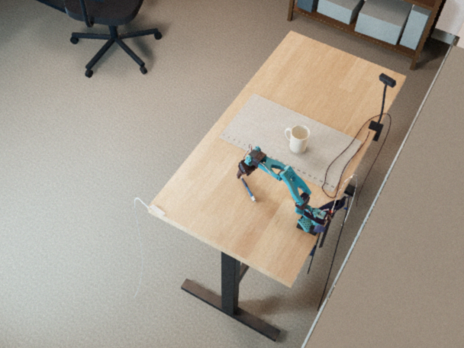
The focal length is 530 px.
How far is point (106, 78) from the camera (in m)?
3.629
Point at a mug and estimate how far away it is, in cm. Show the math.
Pixel: (299, 137)
Edges: (295, 125), (302, 151)
Apparent size = √((302 - 295)² + (151 - 125)²) = 27 px
Real size ≈ 11.1 cm
Depth = focal length · real size / apparent size = 530 · 11.1 / 27 = 217.9 cm
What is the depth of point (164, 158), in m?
3.264
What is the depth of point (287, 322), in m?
2.708
